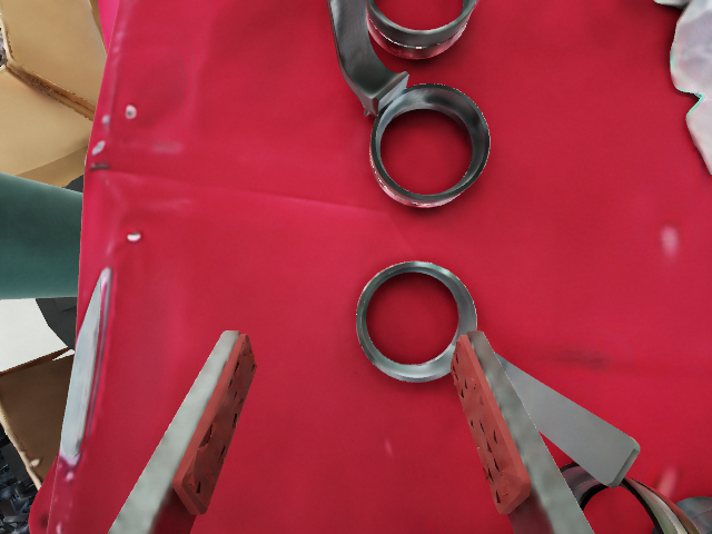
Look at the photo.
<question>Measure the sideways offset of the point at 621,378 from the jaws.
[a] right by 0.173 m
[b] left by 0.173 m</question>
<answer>a</answer>
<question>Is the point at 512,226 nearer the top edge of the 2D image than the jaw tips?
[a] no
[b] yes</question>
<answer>b</answer>
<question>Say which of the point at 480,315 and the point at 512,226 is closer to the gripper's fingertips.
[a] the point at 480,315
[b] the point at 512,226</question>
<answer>a</answer>
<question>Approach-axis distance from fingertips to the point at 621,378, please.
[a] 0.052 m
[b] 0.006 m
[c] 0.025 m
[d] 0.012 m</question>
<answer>a</answer>
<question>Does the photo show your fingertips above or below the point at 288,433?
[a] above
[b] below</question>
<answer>a</answer>
